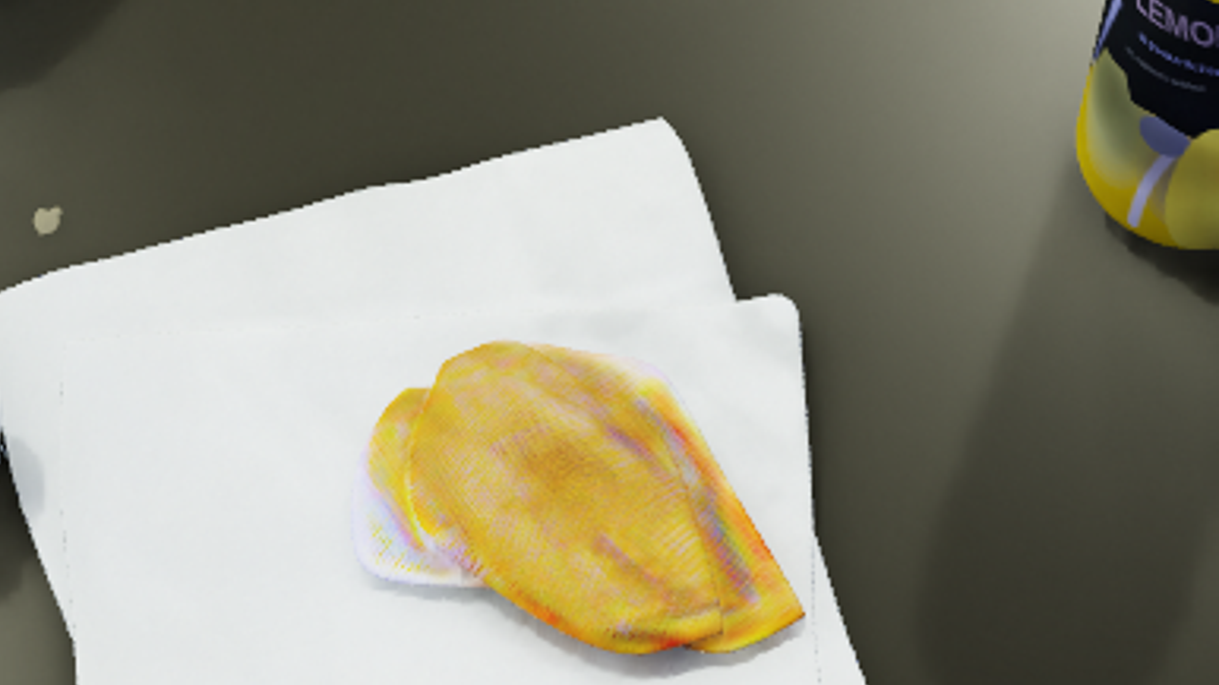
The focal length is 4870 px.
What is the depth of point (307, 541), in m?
1.119
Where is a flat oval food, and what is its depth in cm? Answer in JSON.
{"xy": [639, 572], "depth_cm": 110.2}
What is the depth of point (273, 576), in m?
1.117
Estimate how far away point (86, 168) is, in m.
1.159
